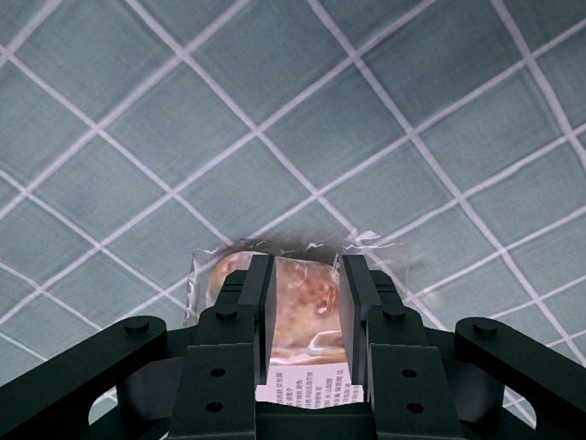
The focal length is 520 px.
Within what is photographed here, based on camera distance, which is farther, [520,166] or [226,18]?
[520,166]

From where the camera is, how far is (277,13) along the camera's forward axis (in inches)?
6.82

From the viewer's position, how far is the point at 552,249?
0.767 ft

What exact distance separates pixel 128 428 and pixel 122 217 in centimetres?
13.3

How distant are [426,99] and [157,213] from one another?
121 mm

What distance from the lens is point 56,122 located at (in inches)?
7.87

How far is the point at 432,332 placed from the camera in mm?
119

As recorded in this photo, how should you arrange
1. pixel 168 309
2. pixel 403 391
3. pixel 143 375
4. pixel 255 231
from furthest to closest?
pixel 168 309, pixel 255 231, pixel 143 375, pixel 403 391

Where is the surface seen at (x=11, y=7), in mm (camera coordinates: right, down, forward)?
(-93, -70, 174)

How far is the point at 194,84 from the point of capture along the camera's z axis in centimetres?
19.0

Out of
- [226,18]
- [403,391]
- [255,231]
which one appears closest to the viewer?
[403,391]

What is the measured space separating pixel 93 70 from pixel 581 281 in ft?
0.759

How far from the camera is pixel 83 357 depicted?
0.328ft

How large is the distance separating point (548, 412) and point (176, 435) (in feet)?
0.208

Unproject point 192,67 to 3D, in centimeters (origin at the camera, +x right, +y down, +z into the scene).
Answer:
(-3.6, -5.4, 18.6)

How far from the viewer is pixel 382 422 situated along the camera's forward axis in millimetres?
74

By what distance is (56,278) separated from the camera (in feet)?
0.830

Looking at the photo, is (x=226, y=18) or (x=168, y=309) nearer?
(x=226, y=18)

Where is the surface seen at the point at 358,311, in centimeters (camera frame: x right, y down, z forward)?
(1.6, 2.2, 12.4)

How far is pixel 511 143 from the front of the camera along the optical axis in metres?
0.201

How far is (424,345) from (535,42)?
4.97 inches

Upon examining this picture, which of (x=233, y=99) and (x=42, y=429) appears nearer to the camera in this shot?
(x=42, y=429)

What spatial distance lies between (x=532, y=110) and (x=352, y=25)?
2.98 inches
